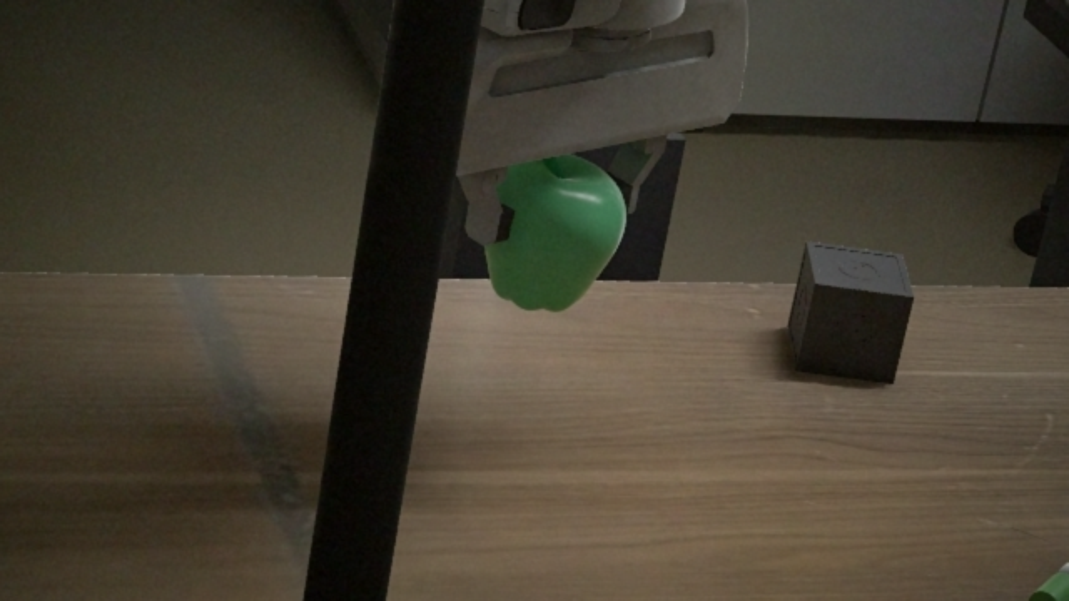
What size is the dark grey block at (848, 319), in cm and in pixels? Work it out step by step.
True span ≈ 7.4 cm
Endpoints: (841, 377), (859, 248)
Apparent span = sqrt((859 - 841)^2 + (377 - 248)^2) = 130 px
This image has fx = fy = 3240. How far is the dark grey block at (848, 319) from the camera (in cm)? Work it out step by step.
Depth = focal length * true span / apparent span = 3240 * 7.4 / 130 = 184.4 cm
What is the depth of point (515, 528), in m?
1.566
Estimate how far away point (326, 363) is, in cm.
168.5
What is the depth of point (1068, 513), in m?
1.669
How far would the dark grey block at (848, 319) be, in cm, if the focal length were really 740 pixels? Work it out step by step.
Depth = focal length * true span / apparent span = 740 * 7.4 / 130 = 42.1 cm
